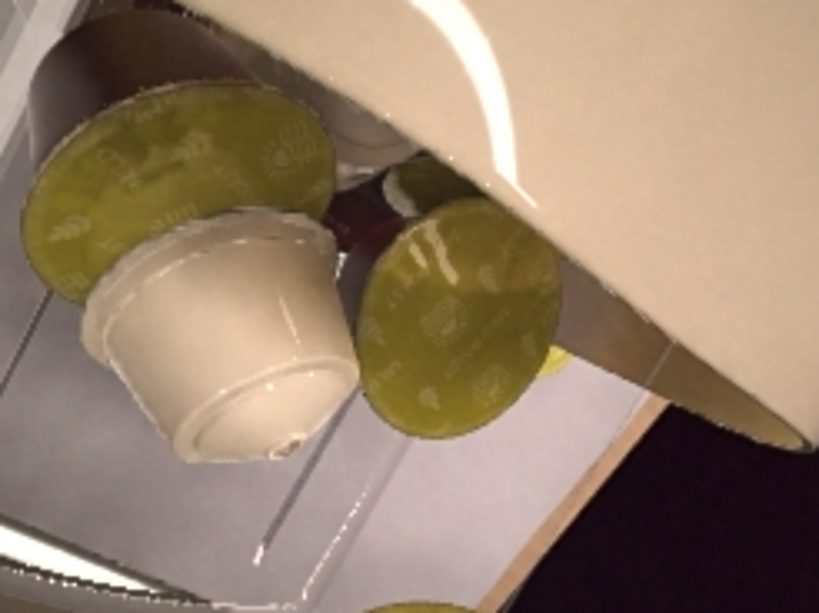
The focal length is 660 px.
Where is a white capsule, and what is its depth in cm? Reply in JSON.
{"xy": [264, 368], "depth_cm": 10.8}
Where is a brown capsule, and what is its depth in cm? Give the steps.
Pixel: (188, 151)
Opposite edges: (30, 182), (282, 91)
Apparent span = sqrt((282 - 30)**2 + (182 - 91)**2) = 268 px
Physical span ~ 3.7 cm
Distance from the camera = focal length * physical span / apparent span = 660 * 3.7 / 268 = 9.1 cm
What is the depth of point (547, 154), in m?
0.05
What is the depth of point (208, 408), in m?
0.11
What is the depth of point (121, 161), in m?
0.09
